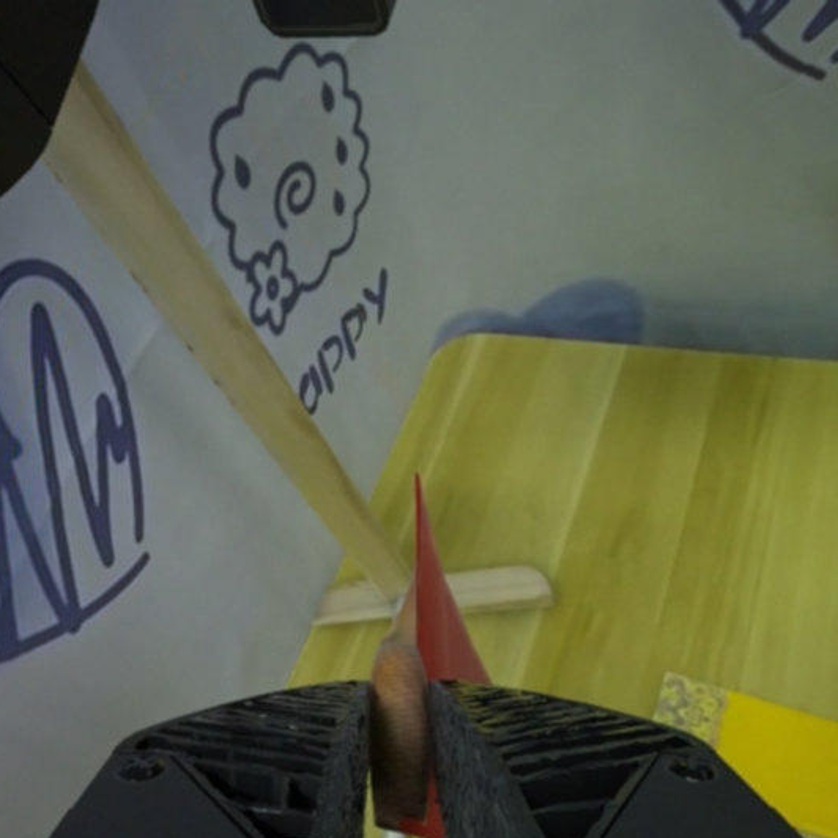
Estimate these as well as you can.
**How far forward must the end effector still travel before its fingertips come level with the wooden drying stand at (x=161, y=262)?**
Still 17.2 centimeters.

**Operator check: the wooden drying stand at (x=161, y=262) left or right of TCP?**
For the wooden drying stand at (x=161, y=262), it's left.

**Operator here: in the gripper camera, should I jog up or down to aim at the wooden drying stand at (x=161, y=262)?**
Nudge it up.

